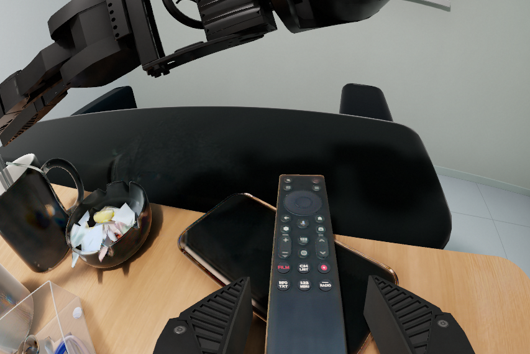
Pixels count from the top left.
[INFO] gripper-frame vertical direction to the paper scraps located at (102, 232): up
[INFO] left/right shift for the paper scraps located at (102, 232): 17.2 cm to the left
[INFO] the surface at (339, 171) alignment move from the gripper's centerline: 5.4 cm to the right, 4.9 cm up
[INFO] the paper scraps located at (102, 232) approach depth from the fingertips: 3.6 cm
